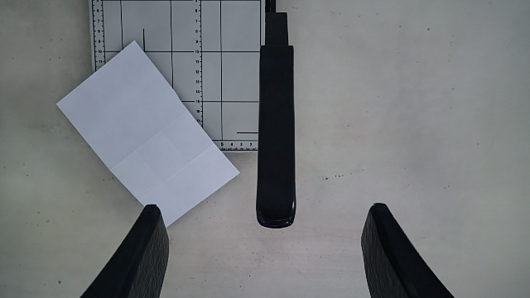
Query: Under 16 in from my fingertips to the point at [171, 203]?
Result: Yes
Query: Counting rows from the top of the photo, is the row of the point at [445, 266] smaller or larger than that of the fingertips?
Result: Larger
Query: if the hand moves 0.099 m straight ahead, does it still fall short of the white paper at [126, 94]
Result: Yes
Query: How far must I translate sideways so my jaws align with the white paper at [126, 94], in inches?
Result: Left: 5.6 in
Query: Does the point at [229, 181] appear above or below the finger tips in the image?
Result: Above
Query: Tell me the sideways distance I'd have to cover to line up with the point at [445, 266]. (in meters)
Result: Right: 0.212 m
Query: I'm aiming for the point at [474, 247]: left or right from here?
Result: Right
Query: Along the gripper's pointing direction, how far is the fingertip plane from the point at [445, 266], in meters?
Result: About 0.156 m
